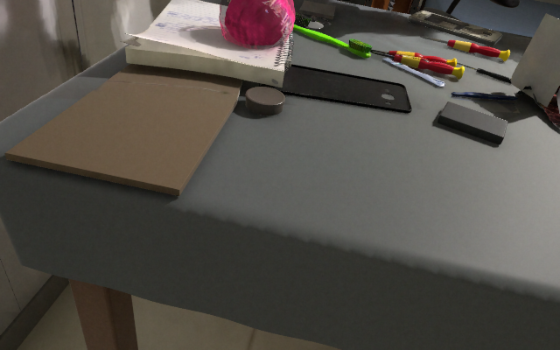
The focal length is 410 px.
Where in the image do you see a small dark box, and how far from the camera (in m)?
(486, 126), 0.388 m

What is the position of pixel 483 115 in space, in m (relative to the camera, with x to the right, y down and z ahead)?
(0.201, -0.059, 0.408)

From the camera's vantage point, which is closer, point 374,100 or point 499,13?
point 374,100

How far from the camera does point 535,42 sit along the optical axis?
0.454 meters

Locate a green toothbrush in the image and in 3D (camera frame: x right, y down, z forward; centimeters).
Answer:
(365,49), at (10.6, -15.6, 51.4)

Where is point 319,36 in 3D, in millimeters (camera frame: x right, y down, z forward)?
(53, -183, 546)

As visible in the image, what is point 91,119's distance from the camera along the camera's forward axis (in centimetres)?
31.3

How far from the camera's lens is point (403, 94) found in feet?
1.457

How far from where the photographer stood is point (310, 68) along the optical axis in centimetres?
46.2

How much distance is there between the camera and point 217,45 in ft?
1.381

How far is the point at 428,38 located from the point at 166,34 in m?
0.391

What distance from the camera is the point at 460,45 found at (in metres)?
0.596

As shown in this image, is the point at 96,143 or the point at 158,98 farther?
the point at 158,98

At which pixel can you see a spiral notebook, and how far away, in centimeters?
(185, 31), 44.2 centimeters

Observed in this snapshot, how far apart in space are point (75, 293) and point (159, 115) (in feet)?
0.650

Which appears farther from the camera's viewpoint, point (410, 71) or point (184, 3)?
point (184, 3)

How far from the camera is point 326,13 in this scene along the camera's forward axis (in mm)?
646

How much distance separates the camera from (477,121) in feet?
1.295

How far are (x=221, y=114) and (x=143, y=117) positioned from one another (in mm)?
62

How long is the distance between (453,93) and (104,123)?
0.360 meters
